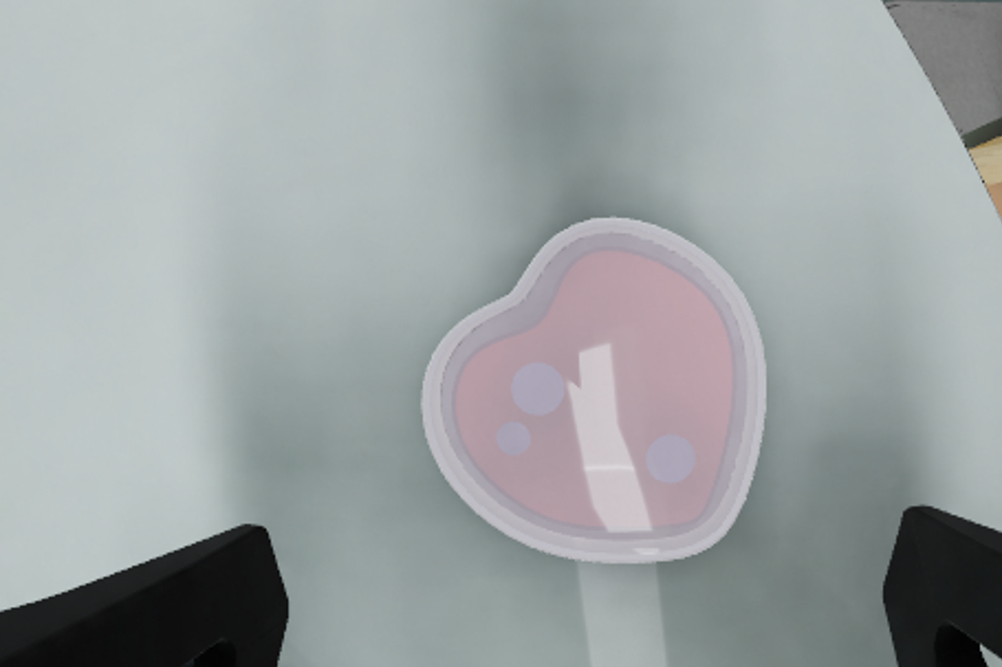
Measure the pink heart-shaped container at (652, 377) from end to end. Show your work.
True size ≈ 5.3 cm
Endpoints: (489, 522), (742, 292)
Size in the image = sqrt((742 - 489)^2 + (522 - 292)^2) = 342 px
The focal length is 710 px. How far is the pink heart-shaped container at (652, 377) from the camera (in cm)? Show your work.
Depth = focal length * true size / size in the image = 710 * 5.3 / 342 = 11.0 cm
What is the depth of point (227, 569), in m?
0.066
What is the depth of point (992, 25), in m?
0.637
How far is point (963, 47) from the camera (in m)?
0.635
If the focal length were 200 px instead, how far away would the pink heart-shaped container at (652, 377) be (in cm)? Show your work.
Depth = focal length * true size / size in the image = 200 * 5.3 / 342 = 3.1 cm
